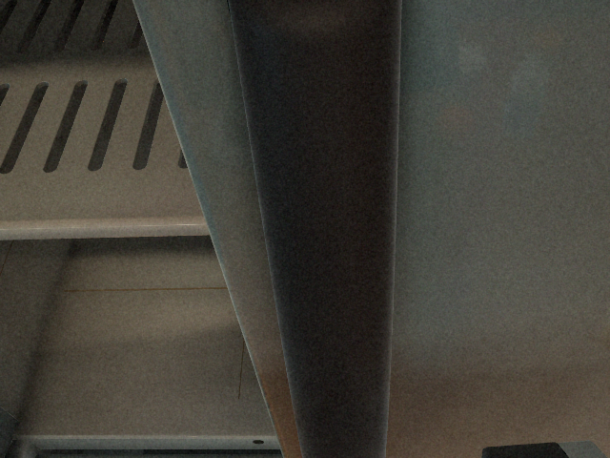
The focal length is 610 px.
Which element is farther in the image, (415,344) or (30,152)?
(30,152)

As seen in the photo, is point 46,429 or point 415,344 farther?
point 46,429

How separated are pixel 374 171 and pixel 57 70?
0.842 ft

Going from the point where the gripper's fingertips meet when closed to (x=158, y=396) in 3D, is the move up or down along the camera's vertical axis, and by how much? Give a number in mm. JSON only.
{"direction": "down", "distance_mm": 60}

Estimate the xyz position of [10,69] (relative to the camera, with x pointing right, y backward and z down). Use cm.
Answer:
(-14.2, -29.5, -7.7)

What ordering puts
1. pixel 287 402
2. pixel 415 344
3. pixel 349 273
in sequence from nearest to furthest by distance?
1. pixel 349 273
2. pixel 415 344
3. pixel 287 402

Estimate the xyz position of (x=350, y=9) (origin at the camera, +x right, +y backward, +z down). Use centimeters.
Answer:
(0.5, -6.6, -2.4)

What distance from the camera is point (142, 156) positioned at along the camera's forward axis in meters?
0.434

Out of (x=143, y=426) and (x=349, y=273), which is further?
(x=143, y=426)

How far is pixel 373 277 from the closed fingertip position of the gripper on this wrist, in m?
0.032

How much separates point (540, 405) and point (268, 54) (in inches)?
6.23

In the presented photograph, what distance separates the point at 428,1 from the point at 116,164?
0.198 meters

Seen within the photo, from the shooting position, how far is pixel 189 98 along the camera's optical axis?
86 millimetres

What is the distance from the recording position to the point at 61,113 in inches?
10.72

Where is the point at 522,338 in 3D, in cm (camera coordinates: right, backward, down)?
(5.4, -15.0, 2.7)

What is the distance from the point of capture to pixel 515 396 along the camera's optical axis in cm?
17.9

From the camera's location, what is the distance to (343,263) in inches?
3.43

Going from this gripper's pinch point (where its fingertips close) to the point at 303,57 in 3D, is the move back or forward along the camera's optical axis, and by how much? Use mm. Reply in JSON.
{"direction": "back", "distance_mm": 23}

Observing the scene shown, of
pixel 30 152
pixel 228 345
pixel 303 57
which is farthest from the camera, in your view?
pixel 228 345

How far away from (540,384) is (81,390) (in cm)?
28.5

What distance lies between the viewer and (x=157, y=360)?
14.79 inches

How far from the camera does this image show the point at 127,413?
356 mm

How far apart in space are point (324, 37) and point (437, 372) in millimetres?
118

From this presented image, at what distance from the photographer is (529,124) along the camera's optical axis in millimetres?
93

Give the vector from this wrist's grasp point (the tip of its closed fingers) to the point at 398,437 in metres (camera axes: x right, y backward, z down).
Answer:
(0.026, -0.110, 0.030)

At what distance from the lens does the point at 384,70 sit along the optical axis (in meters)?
0.072
